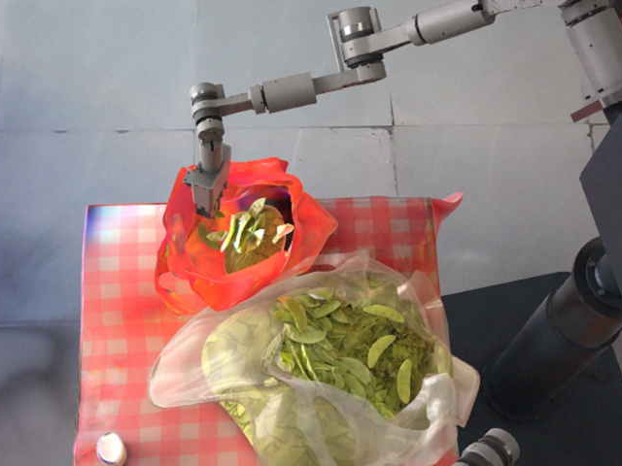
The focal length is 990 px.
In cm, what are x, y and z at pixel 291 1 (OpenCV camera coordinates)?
(-6.4, -74.2, 318.8)

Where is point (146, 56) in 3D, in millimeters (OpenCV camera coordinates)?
(-509, -546, 3088)

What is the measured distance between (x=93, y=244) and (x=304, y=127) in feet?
3.643

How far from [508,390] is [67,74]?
1652mm

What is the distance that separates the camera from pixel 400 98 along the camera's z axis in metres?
3.064

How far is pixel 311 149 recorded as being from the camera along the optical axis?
2.985m

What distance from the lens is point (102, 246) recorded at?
6.706 feet

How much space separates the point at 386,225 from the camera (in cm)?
208.5

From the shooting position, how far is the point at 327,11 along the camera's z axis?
3.179 meters

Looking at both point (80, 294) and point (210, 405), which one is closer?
point (210, 405)

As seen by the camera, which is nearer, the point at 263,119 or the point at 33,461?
the point at 33,461

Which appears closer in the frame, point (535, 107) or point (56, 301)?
point (56, 301)

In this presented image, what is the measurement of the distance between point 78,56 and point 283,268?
1502 millimetres

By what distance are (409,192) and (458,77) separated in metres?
0.436

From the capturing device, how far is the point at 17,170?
2.921 meters

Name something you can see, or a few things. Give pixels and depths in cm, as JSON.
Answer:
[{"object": "translucent plastic bag", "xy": [279, 385], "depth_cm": 177.3}, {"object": "loose pea pod", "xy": [309, 340], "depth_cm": 186.2}, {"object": "green pea pod", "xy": [374, 349], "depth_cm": 191.2}]

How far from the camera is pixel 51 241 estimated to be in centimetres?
284.0

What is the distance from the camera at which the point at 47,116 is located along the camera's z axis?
117.90 inches
